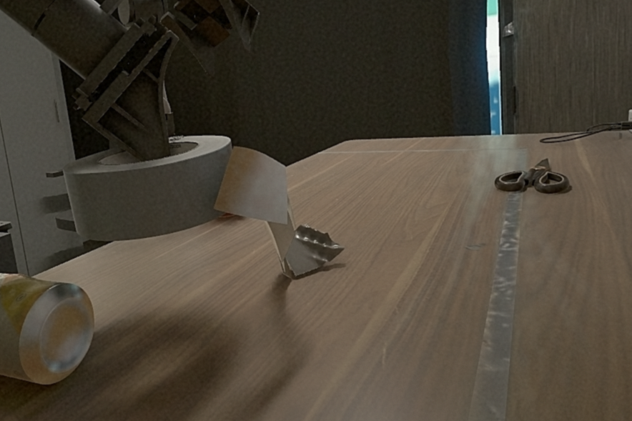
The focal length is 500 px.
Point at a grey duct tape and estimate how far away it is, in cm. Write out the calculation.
Pixel: (126, 192)
Edges: (62, 169), (293, 214)
Size in the image = sqrt((293 - 62)^2 + (214 - 169)^2) = 235 px
Real size ≈ 17.2 cm
Depth = focal length * real size / size in the image = 500 * 17.2 / 235 = 36.6 cm
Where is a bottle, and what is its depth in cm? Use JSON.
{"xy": [60, 315], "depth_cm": 34.5}
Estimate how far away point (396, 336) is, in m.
0.356
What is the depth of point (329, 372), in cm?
32.2
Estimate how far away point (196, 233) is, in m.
0.664
